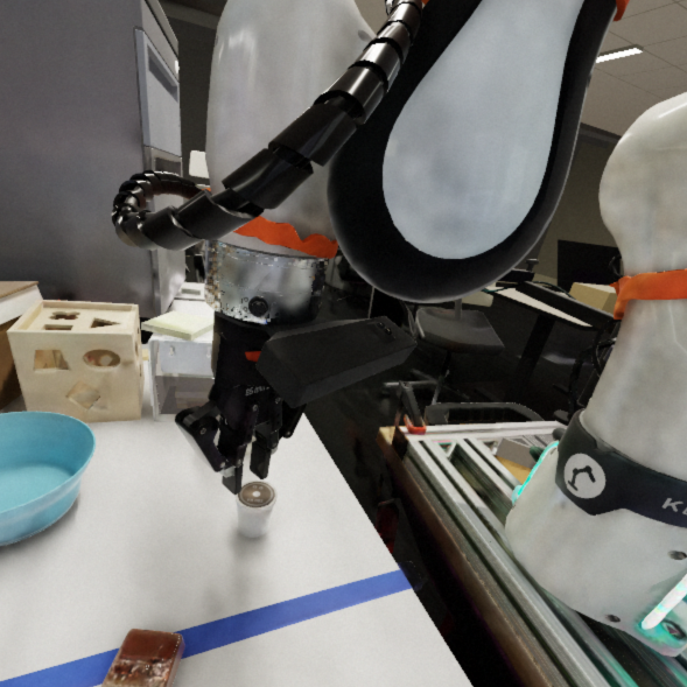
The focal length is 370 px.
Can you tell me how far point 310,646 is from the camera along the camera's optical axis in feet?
0.95

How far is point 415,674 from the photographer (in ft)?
0.93

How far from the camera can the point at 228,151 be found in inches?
8.95

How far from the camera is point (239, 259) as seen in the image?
242 mm

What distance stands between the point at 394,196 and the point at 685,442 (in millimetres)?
267

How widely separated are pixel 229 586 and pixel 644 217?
45.9 cm

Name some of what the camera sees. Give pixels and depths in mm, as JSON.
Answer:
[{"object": "small brown packet", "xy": [133, 678], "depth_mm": 234}, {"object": "dark grey chair", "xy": [448, 333], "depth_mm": 2174}, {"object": "coffee pod", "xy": [252, 500], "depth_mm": 380}, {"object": "wooden shape sorter box", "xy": [56, 356], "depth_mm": 598}]

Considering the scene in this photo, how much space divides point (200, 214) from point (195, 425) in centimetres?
20.3

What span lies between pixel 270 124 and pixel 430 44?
0.333 feet

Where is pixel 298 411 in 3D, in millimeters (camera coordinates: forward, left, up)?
(362, 49, -74)

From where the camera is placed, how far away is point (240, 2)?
0.21m

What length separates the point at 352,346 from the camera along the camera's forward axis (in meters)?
0.25

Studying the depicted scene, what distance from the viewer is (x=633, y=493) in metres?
0.27

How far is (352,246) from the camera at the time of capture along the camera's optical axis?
17.7 cm

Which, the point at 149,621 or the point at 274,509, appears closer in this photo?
the point at 149,621

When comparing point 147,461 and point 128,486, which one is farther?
point 147,461

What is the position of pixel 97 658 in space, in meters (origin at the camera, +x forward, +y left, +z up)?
(0.251, 0.198, -0.253)

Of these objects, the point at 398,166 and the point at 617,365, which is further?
the point at 617,365
